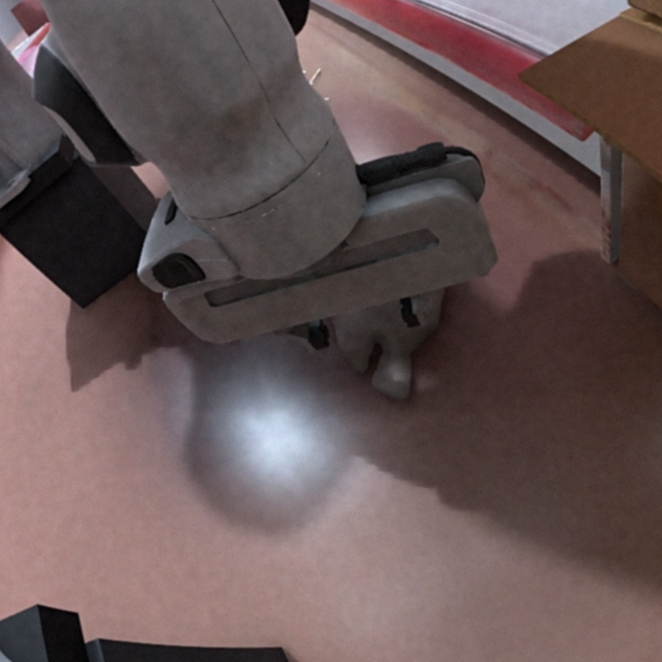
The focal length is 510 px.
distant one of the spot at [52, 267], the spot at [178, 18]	the spot at [52, 267]
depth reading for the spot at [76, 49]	0.151 m
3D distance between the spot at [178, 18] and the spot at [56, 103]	0.093 m
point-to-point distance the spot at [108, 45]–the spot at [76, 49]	0.019 m
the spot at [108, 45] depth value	0.145 m
